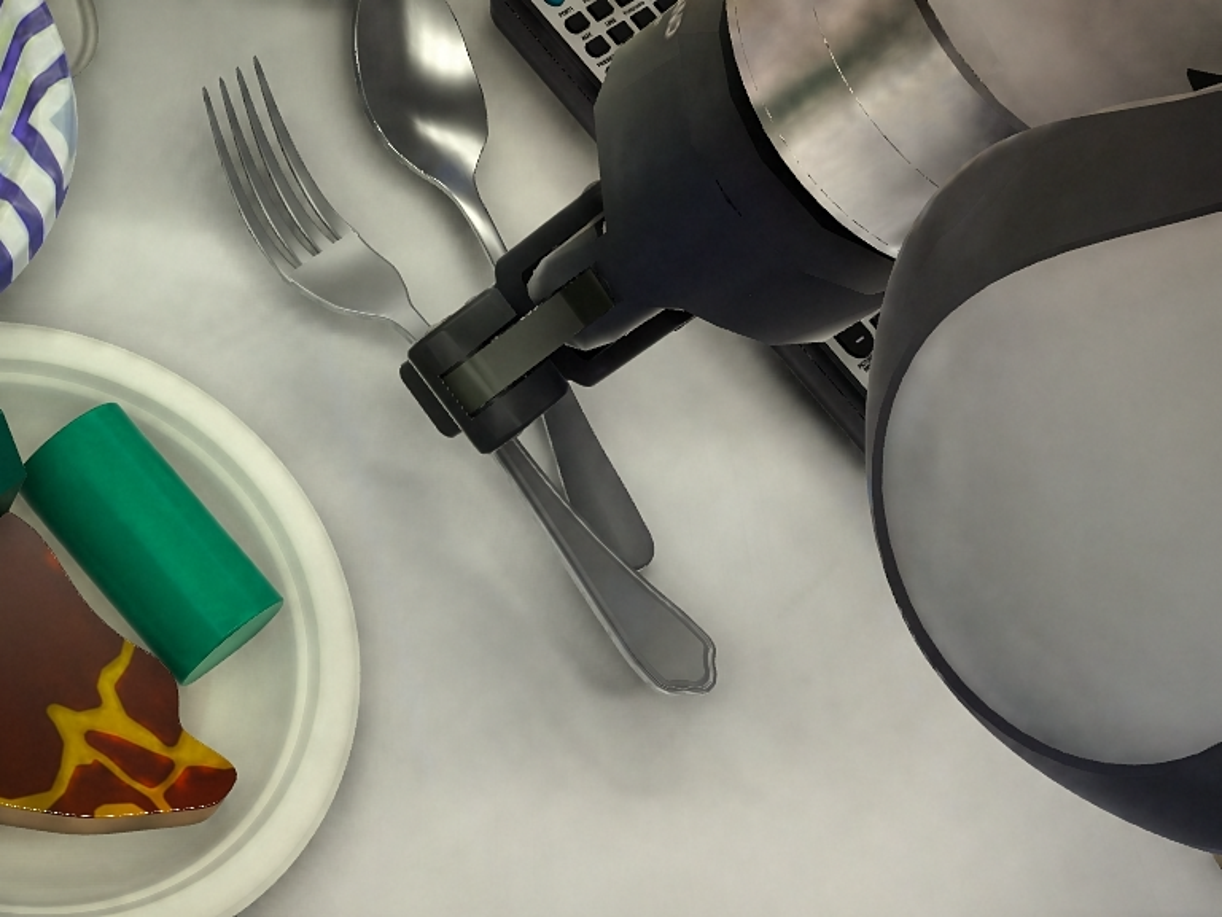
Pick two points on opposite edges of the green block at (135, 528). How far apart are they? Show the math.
Real size ≈ 6.3 cm
Edge pixels: (55, 434), (238, 649)
Apparent size = √((238 − 55)² + (649 − 434)²) = 282 px
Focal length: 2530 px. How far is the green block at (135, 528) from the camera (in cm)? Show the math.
Distance = focal length × real size ÷ apparent size = 2530 × 6.3 ÷ 282 = 56.5 cm
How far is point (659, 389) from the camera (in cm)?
67.9
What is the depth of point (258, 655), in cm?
58.5
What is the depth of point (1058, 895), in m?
0.662
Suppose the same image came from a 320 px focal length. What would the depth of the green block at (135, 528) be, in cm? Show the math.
Distance = focal length × real size ÷ apparent size = 320 × 6.3 ÷ 282 = 7.1 cm
